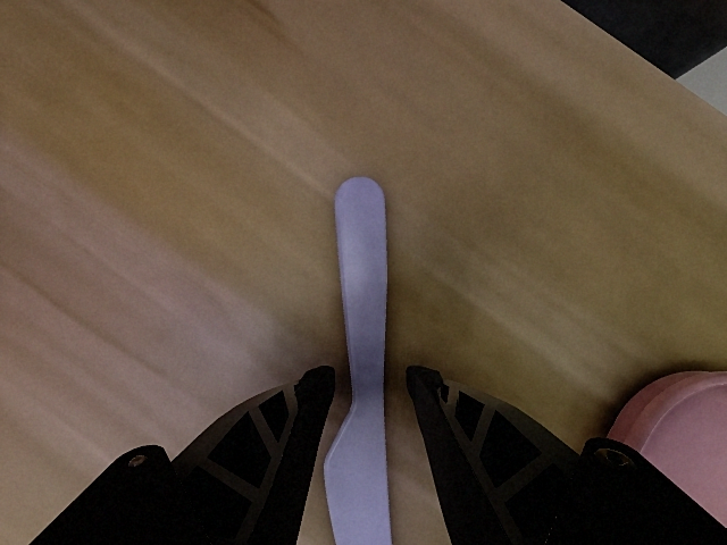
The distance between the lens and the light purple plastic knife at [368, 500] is 120 mm.
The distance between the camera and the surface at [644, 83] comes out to 129 mm.
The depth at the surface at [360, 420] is 121 mm.
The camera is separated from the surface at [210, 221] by 126 mm.
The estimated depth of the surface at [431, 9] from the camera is 129 mm.
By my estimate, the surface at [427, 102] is 128 mm from the camera.
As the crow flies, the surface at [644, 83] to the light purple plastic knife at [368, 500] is 197 mm.
